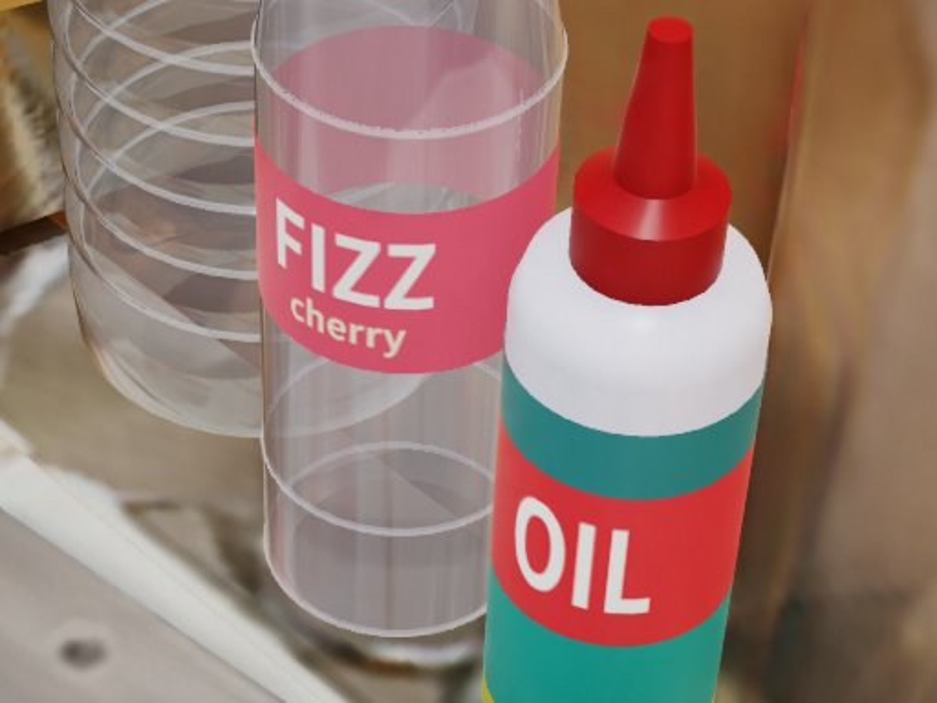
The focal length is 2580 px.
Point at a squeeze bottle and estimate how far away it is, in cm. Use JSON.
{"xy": [621, 504], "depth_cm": 37.2}
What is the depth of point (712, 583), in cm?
39.3
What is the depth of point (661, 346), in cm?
35.5
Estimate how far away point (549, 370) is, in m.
0.362
